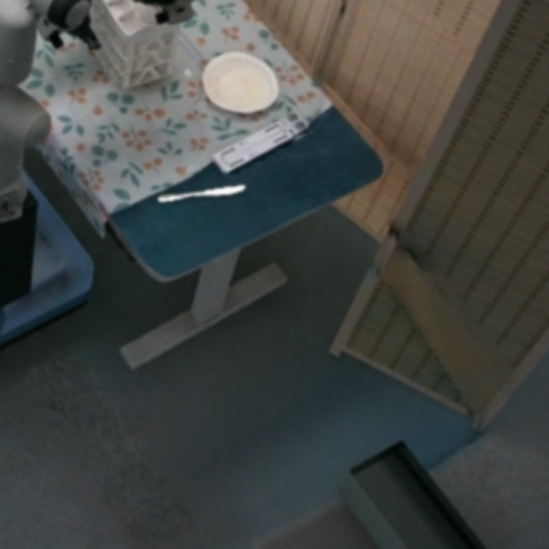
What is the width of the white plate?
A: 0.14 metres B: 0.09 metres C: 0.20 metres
C
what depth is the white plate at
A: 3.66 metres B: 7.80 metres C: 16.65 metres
A
